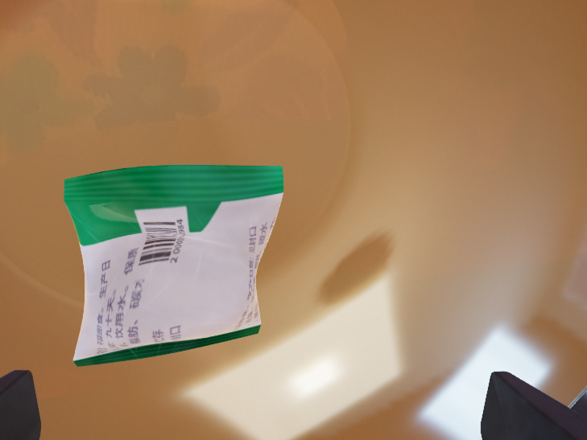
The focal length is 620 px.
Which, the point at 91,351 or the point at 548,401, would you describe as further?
the point at 91,351

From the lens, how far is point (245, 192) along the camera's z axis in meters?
0.193

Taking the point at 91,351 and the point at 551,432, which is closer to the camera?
the point at 551,432

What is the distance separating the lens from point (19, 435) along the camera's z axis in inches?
4.08

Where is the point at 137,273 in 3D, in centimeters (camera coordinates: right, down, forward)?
(-4.7, 1.6, 18.9)

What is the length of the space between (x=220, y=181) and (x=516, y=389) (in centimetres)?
11.2

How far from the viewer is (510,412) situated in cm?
10.3

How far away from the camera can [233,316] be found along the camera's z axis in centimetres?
21.5

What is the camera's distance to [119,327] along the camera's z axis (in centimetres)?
19.4

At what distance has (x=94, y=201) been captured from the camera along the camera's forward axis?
0.563ft

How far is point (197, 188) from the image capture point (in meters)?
0.184

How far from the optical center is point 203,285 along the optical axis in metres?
0.203

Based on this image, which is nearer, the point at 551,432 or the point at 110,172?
the point at 551,432

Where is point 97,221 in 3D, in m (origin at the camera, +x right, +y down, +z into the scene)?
(-0.055, 0.000, 0.173)

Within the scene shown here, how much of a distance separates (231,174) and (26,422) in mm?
101

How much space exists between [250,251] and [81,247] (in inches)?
2.05

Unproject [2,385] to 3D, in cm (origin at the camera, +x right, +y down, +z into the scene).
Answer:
(-4.6, 2.6, 9.9)

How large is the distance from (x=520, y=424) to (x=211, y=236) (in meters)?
0.109

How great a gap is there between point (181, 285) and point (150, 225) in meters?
0.029

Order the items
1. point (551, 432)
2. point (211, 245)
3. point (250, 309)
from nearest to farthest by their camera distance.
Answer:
point (551, 432), point (211, 245), point (250, 309)

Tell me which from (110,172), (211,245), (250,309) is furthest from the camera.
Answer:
(250,309)

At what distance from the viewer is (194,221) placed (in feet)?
0.597

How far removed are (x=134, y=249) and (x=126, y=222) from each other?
0.036 ft
